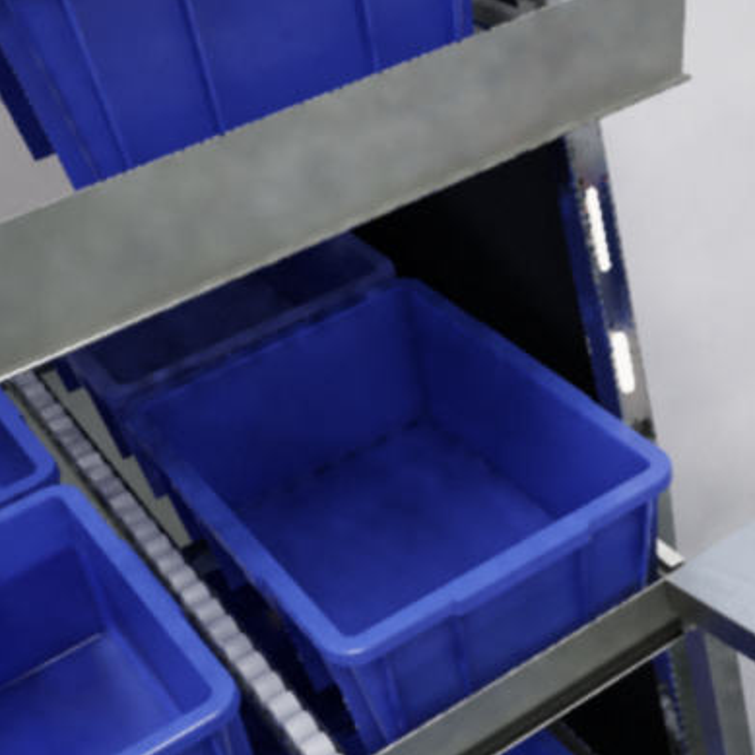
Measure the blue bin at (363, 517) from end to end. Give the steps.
Actual span ≈ 41.3 cm
Opposite edges: (232, 589), (570, 382)
Span in pixels = sqrt((570 - 232)^2 + (589 - 382)^2) = 396 px
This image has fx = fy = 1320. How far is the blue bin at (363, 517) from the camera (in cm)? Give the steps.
Depth = focal length * actual span / span in pixels = 1320 * 41.3 / 396 = 137.7 cm
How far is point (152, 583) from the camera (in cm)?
113.4
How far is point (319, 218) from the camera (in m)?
0.941
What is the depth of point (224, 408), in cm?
139.2
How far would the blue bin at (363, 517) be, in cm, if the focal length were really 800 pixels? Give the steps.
Depth = focal length * actual span / span in pixels = 800 * 41.3 / 396 = 83.4 cm
